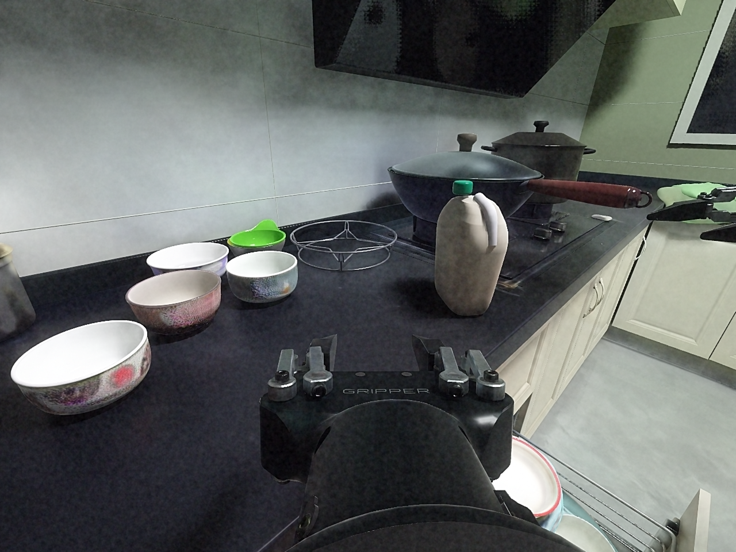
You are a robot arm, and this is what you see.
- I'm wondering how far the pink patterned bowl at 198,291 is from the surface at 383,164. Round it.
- ~63 centimeters
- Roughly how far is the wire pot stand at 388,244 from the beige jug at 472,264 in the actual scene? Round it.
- ~24 centimeters
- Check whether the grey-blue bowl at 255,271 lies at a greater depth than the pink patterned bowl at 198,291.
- Yes
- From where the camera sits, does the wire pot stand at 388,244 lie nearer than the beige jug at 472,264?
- No
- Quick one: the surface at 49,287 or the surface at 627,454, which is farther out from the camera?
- The surface at 627,454
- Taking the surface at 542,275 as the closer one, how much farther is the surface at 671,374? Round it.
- ~85 centimeters
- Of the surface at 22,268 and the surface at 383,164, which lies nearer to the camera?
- The surface at 22,268
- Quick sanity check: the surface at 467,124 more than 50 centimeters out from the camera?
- Yes
